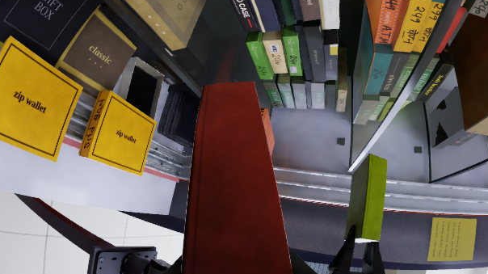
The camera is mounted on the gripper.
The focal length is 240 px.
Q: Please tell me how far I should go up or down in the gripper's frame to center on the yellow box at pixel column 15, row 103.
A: Up by 5.5 cm.
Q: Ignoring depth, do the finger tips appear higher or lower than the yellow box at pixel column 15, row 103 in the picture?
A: Lower.
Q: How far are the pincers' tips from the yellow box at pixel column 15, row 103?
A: 27.4 cm.
